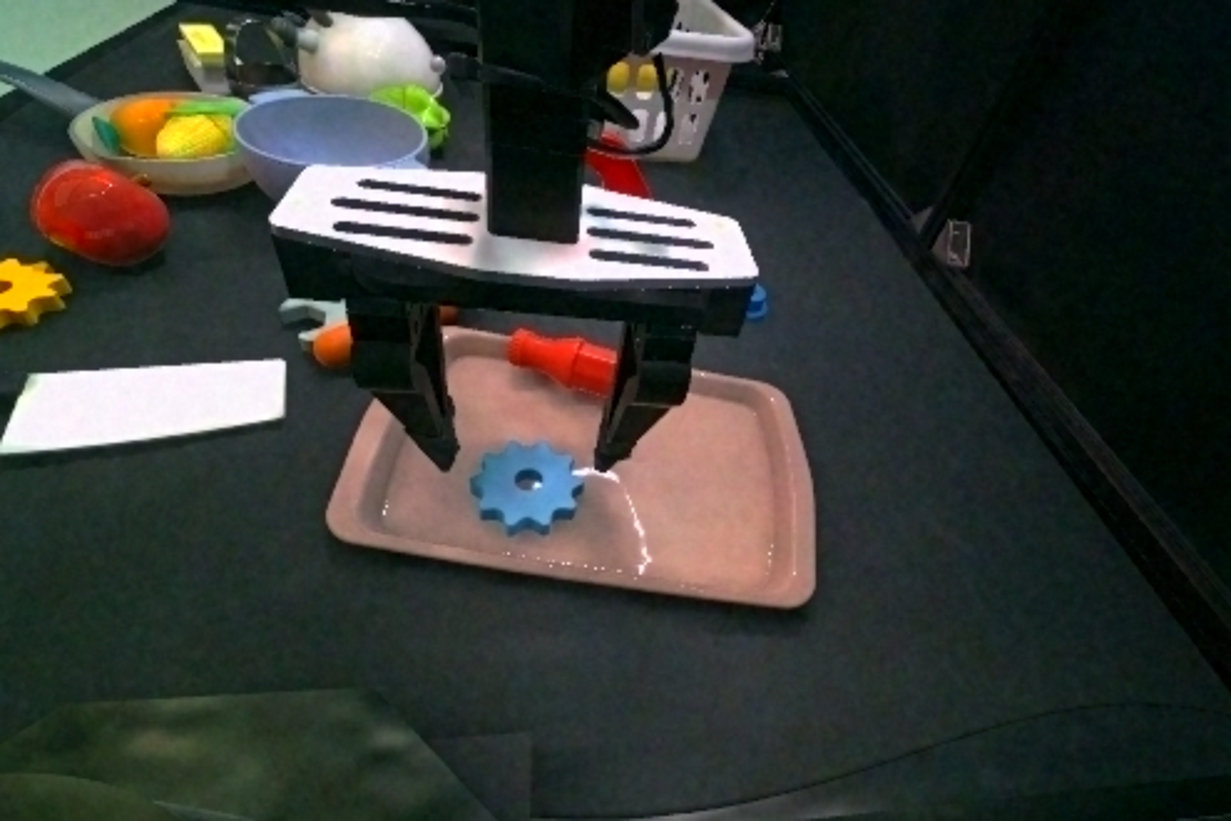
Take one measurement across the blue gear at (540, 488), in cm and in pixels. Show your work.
Physical span ≈ 5.3 cm
Edges: (470, 488), (583, 488)
Span in pixels = 583 − 470 = 113 px
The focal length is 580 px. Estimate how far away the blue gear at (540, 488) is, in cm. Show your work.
Distance from the camera = focal length × physical span / span in pixels = 580 × 5.3 / 113 = 27.2 cm
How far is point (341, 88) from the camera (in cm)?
51.1
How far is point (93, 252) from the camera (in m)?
0.321
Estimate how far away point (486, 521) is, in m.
0.268
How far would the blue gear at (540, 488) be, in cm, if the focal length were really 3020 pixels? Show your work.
Distance from the camera = focal length × physical span / span in pixels = 3020 × 5.3 / 113 = 141.6 cm
